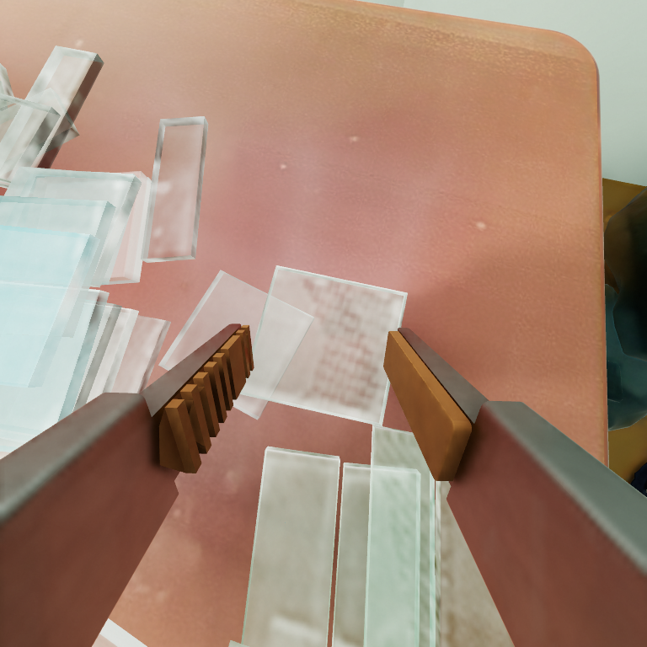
Q: Which sits in front relative to the camera, the long clear plate seen at column 294, row 560 or the spot at column 109, row 58?
A. the long clear plate seen at column 294, row 560 B. the spot at column 109, row 58
A: A
Q: Would you say the clear strip seen at column 180, row 141 lies more than 8 cm from where the camera is?
A. Yes B. No
A: A
Q: Estimate depth: the spot at column 355, row 72.
A. 27.2 cm B. 12.4 cm
A: B
Q: distance the long clear plate seen at column 294, row 560 and the clear square seen at column 341, row 337
A. 17.5 cm B. 8.6 cm C. 71.6 cm D. 35.4 cm
A: B
